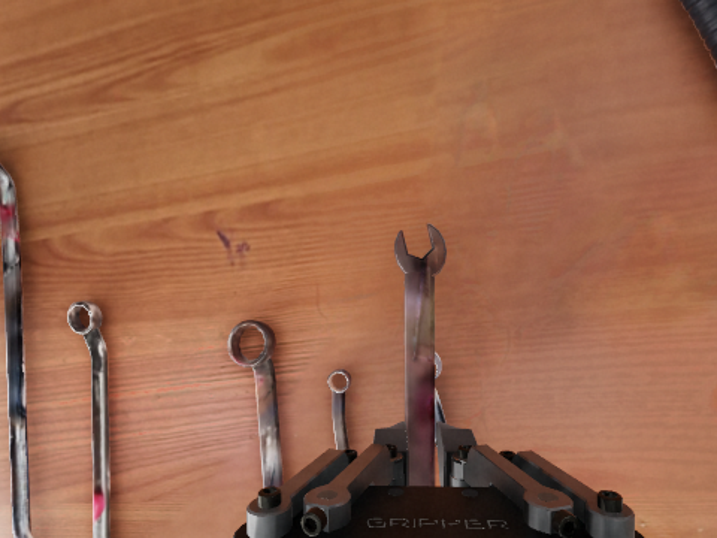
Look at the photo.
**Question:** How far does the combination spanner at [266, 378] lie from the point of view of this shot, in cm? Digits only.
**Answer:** 30.0

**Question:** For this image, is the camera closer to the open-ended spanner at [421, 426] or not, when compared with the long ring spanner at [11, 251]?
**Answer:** yes

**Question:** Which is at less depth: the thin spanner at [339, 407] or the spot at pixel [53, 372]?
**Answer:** thin spanner at [339, 407]

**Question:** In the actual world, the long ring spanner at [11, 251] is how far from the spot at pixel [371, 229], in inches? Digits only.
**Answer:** 10.1

